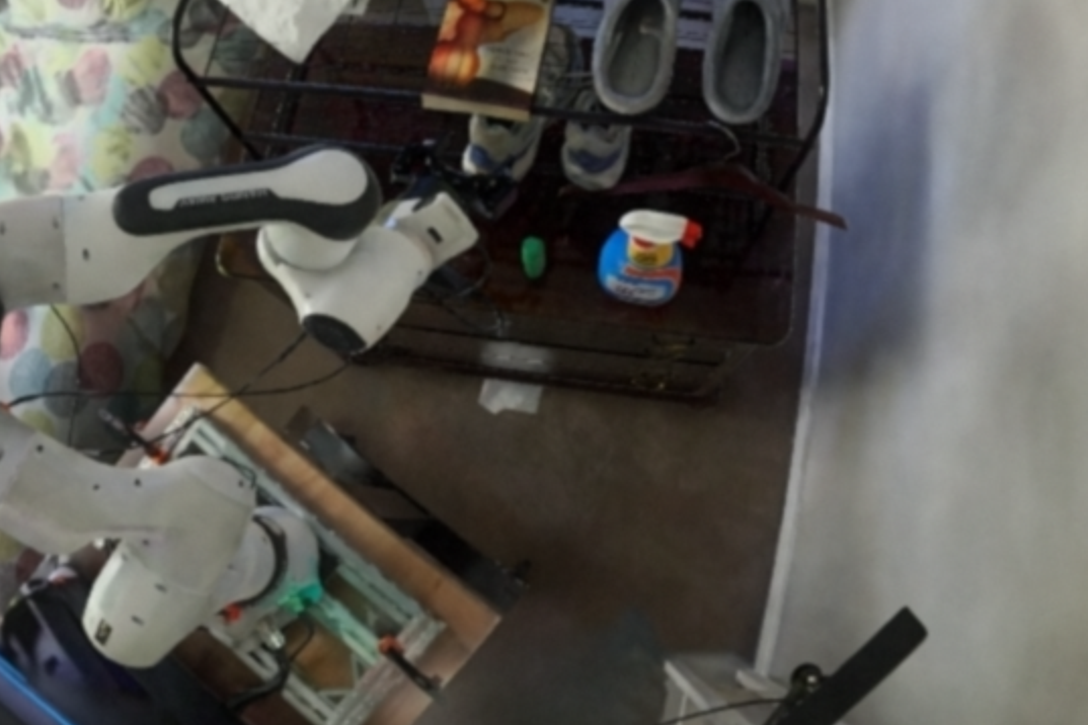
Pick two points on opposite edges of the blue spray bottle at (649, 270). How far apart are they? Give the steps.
Actual size ≈ 11.5 cm
Endpoints: (599, 259), (680, 278)
Size in the image = √((680 − 599)² + (278 − 259)²) = 83 px
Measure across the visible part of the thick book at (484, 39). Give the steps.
Actual size ≈ 13.3 cm
Endpoints: (440, 31), (544, 52)
Size in the image = √((544 − 440)² + (52 − 31)²) = 106 px
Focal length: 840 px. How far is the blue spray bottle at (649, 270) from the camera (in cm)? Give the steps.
Distance from the camera = focal length × actual size ÷ size in the image = 840 × 11.5 ÷ 83 = 116.4 cm
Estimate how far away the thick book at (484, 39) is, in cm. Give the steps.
Distance from the camera = focal length × actual size ÷ size in the image = 840 × 13.3 ÷ 106 = 105.4 cm
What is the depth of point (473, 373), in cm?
191.3
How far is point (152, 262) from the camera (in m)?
0.770
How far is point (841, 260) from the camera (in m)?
1.759
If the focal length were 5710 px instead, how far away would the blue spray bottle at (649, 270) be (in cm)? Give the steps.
Distance from the camera = focal length × actual size ÷ size in the image = 5710 × 11.5 ÷ 83 = 791.1 cm
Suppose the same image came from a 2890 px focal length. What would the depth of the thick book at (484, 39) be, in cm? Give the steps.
Distance from the camera = focal length × actual size ÷ size in the image = 2890 × 13.3 ÷ 106 = 362.6 cm
